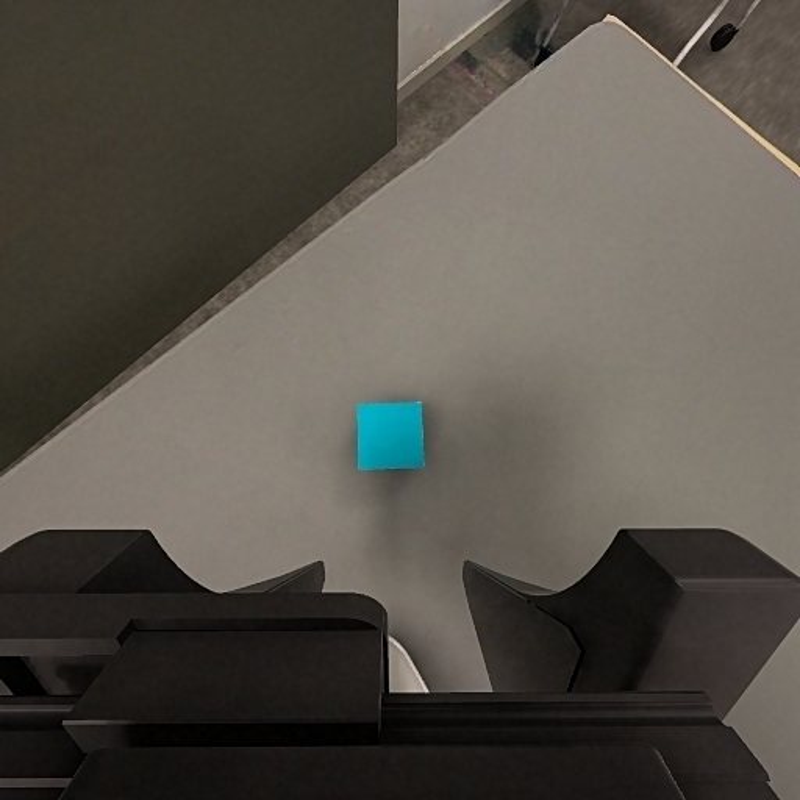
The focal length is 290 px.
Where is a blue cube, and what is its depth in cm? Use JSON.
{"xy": [389, 441], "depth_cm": 17.4}
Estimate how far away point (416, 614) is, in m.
0.197
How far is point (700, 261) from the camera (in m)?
0.242
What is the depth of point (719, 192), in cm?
25.3
